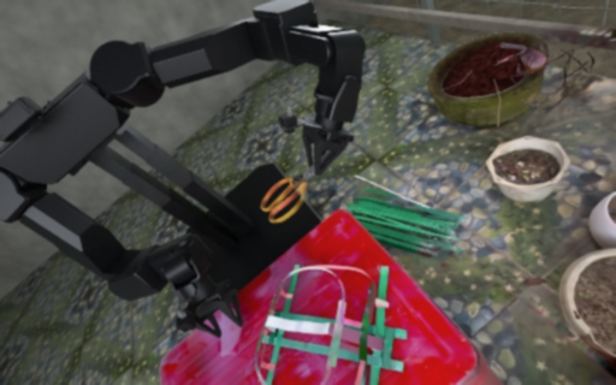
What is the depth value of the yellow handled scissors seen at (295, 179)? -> 63.1 centimetres
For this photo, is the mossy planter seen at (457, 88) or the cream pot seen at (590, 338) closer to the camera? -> the cream pot
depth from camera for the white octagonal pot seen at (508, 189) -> 96.0 centimetres
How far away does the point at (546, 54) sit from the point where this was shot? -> 106.7 centimetres
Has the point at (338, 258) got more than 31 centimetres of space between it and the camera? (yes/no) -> yes
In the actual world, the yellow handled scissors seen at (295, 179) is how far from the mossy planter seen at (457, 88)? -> 100.4 centimetres
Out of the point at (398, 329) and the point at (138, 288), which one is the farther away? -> the point at (138, 288)
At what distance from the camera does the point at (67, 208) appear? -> 74.4 centimetres
